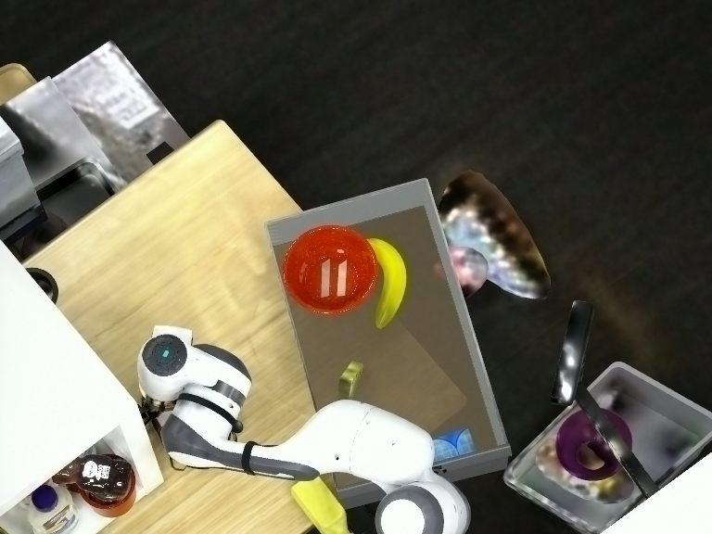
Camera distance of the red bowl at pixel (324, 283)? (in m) 4.63 m
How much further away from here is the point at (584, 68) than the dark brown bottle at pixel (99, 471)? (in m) 1.55 m
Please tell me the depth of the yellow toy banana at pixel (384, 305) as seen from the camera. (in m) 4.58 m
